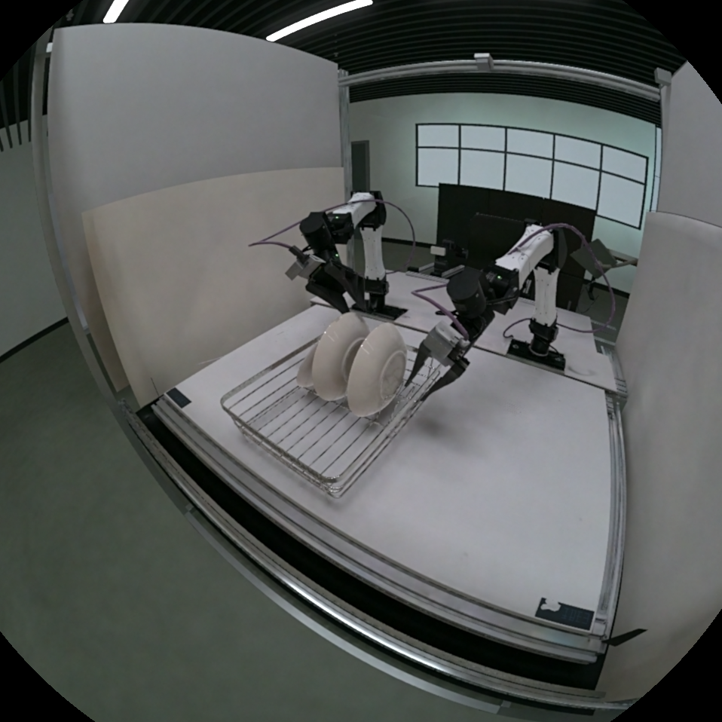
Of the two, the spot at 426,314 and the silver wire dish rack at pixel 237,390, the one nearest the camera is the silver wire dish rack at pixel 237,390.
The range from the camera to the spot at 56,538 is 33.6 inches.
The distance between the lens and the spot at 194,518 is 39.6 inches.
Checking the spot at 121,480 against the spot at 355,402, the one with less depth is the spot at 355,402.
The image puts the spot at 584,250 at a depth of 34.6 inches.
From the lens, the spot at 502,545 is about 16.3 inches away.
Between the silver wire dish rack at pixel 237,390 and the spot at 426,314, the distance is 30.4 inches.
